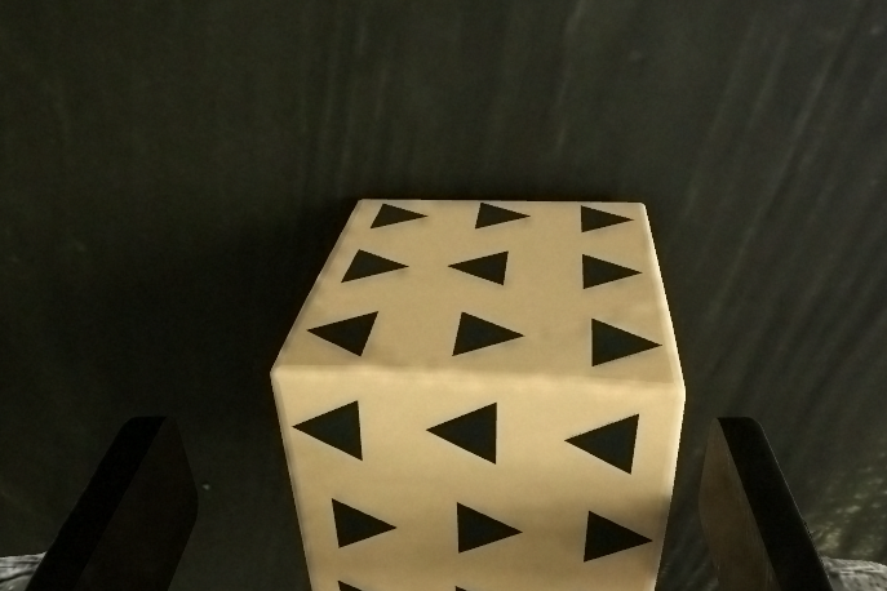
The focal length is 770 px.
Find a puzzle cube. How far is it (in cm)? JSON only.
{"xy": [550, 389], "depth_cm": 10.2}
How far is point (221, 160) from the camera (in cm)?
15.2
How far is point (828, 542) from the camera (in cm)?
19.5
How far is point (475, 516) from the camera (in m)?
0.11
